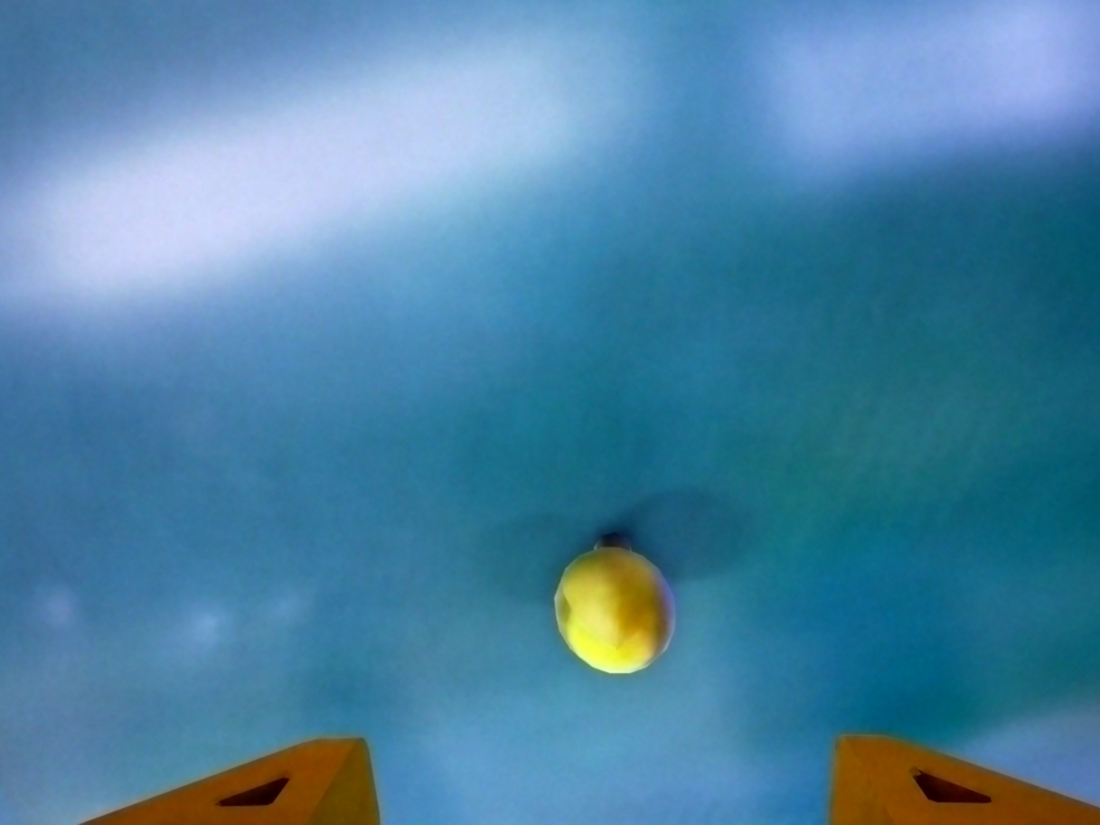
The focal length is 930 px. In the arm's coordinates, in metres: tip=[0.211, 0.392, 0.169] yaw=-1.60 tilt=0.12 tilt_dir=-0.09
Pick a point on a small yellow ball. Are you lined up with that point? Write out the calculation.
Small yellow ball: pixel (625, 599)
Spot straight below the gripper: (598, 430)
Offset right in the image ≈ 0.004 m
Offset up in the image ≈ -0.018 m
Image right, in the arm's axes = (cos(yaw), sin(yaw)) = (cos(-1.60), sin(-1.60)) = (-0.029, -1.000)
Image up, in the arm's axes = (-sin(yaw), cos(yaw)) = (1.000, -0.029)
Move = offset right × image right + offset up × image up = 0.004 × (-0.029, -1.000) + (-0.018) × (1.000, -0.029) = (-0.018, -0.003) m
Target = tip + move = (0.211, 0.392) + (-0.018, -0.003) = (0.193, 0.389) m
Distance to move = √((-0.018)² + (-0.003)²) = 0.018 m
Lined up (within 0.02 m)? 0.018 < 0.02, so yes
